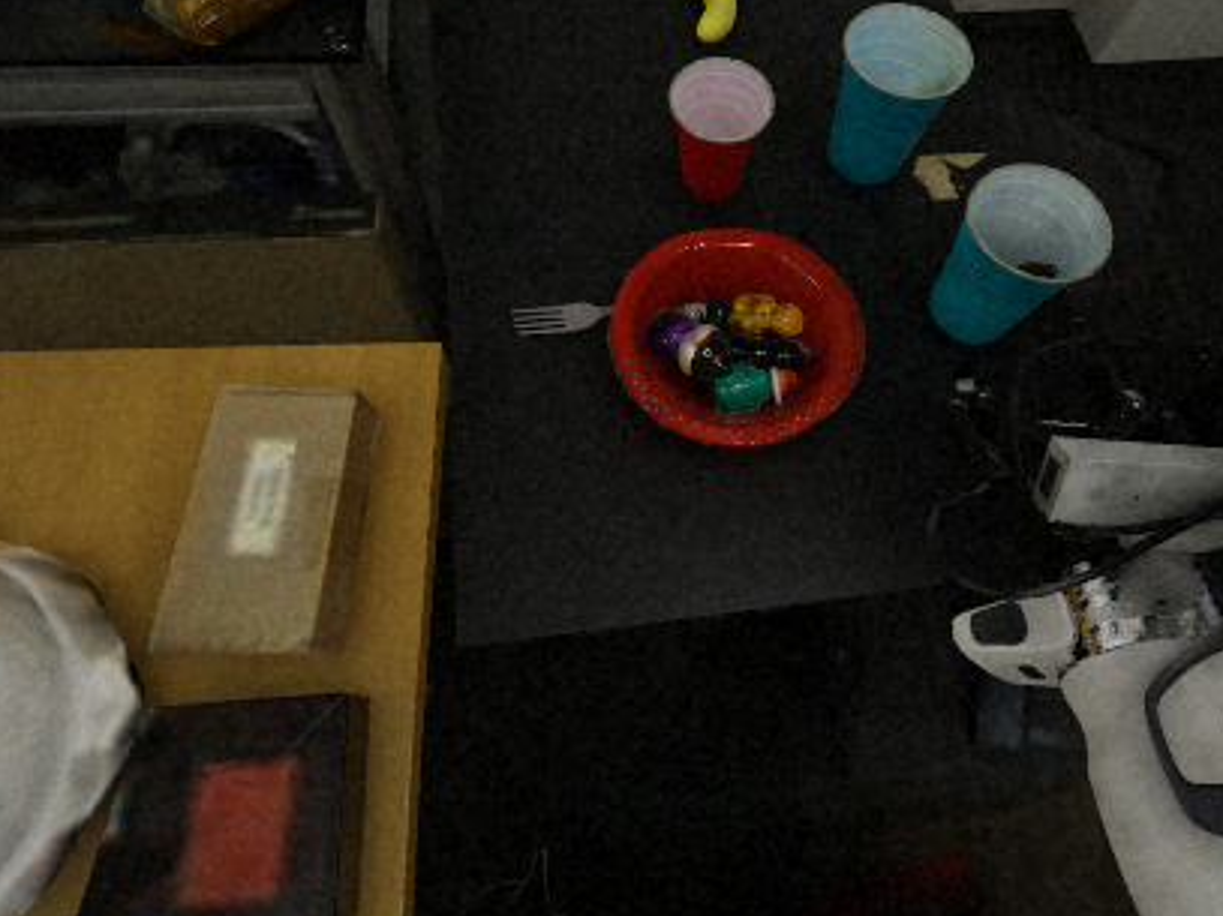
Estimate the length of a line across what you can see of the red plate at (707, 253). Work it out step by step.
Actual size: about 18.1 cm
Opposite edges: (609, 337), (865, 337)
Apparent size = 865 - 609 = 256 px
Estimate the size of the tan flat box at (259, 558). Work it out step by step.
Actual size: about 15.6 cm
Opposite edges: (245, 651), (287, 387)
Apparent size = sqrt((287 - 245)^2 + (651 - 387)^2) = 267 px
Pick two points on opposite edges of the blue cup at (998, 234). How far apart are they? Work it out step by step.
Actual size: about 8.8 cm
Opposite edges: (970, 193), (1043, 299)
Apparent size = sqrt((1043 - 970)^2 + (299 - 193)^2) = 129 px
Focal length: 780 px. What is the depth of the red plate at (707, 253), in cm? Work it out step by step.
Distance = focal length * actual size / apparent size = 780 * 18.1 / 256 = 55.1 cm
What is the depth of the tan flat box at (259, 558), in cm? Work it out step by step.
Distance = focal length * actual size / apparent size = 780 * 15.6 / 267 = 45.6 cm
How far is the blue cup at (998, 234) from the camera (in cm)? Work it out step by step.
Distance = focal length * actual size / apparent size = 780 * 8.8 / 129 = 53.2 cm
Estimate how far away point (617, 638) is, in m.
1.203
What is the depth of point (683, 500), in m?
0.547
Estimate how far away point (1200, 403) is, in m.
0.824
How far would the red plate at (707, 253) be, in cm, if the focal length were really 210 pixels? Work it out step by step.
Distance = focal length * actual size / apparent size = 210 * 18.1 / 256 = 14.8 cm
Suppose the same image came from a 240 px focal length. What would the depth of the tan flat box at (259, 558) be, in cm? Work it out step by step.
Distance = focal length * actual size / apparent size = 240 * 15.6 / 267 = 14.0 cm
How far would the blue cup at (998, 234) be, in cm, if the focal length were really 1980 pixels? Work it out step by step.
Distance = focal length * actual size / apparent size = 1980 * 8.8 / 129 = 135.1 cm
